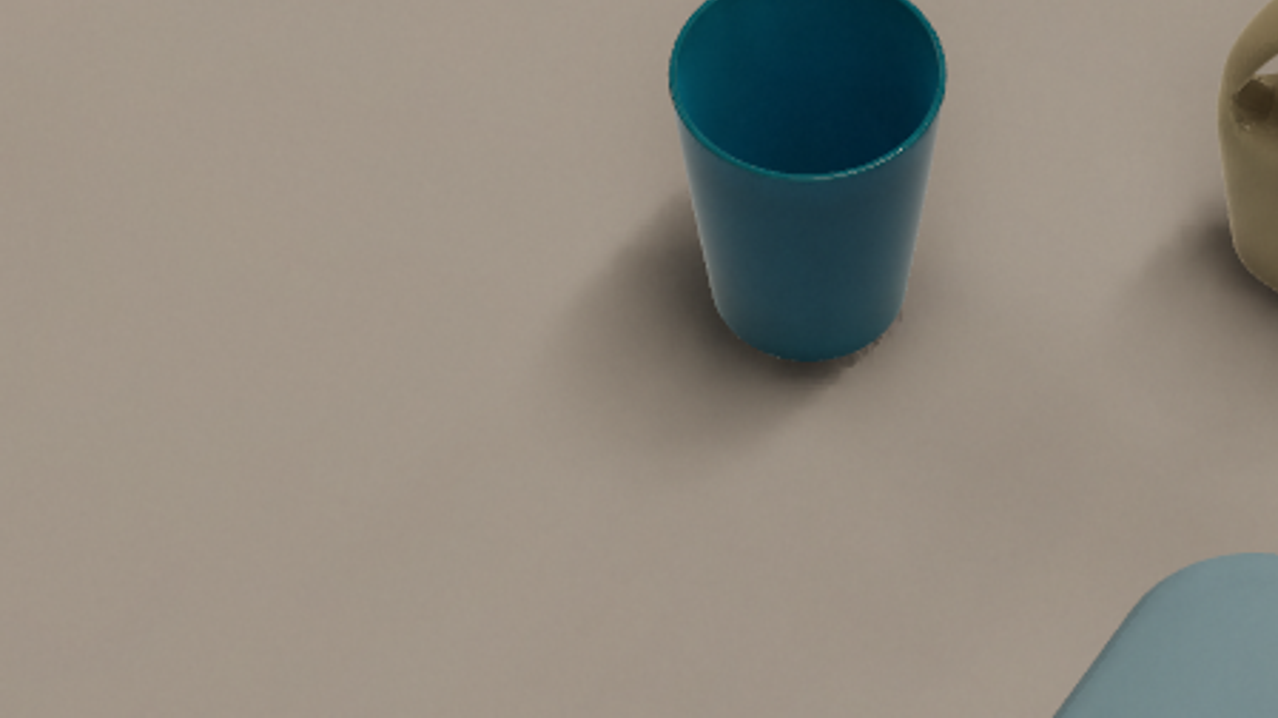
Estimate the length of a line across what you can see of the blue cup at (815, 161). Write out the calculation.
Real size ≈ 3.9 cm
Edges: (689, 187), (936, 137)
Apparent size = √((936 - 689)² + (187 - 137)²) = 252 px
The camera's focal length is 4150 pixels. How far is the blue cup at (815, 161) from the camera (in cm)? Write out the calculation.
Distance = focal length · real size / apparent size = 4150 · 3.9 / 252 = 64.2 cm
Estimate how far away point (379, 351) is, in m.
0.647
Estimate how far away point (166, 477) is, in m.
0.632
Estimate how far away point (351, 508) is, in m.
0.629
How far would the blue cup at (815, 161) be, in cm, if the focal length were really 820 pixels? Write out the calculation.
Distance = focal length · real size / apparent size = 820 · 3.9 / 252 = 12.7 cm
